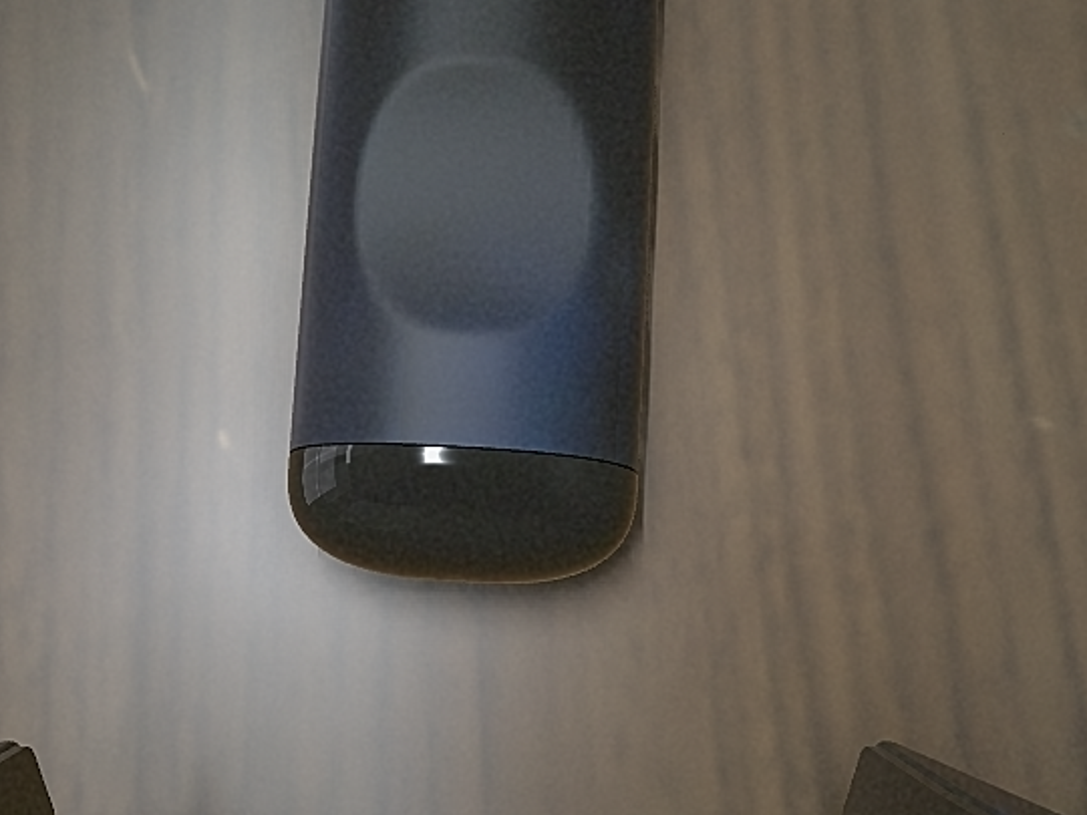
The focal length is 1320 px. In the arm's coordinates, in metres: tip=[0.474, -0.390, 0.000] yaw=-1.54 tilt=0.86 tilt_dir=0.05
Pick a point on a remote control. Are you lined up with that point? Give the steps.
Remote control: at (546, 172)
Spot straight below the gripper: (459, 742)
Error right in the picture ≈ 0.011 m
Error up in the picture ≈ 0.066 m
Picture right, in the arm's axes = (cos(yaw), sin(yaw)) = (cos(-1.54), sin(-1.54)) = (0.031, -1.000)
Picture up, in the arm's axes = (-sin(yaw), cos(yaw)) = (1.000, 0.031)
Move = error right × picture right + error up × picture up = 0.011 × (0.031, -1.000) + 0.066 × (1.000, 0.031) = (0.066, -0.009) m
Goal = tip + move = (0.474, -0.390) + (0.066, -0.009) = (0.540, -0.399) m
Distance to move = √(0.066² + (-0.009)²) = 0.067 m
Lined up (within 0.02 m)? 0.067 ≥ 0.02, so no
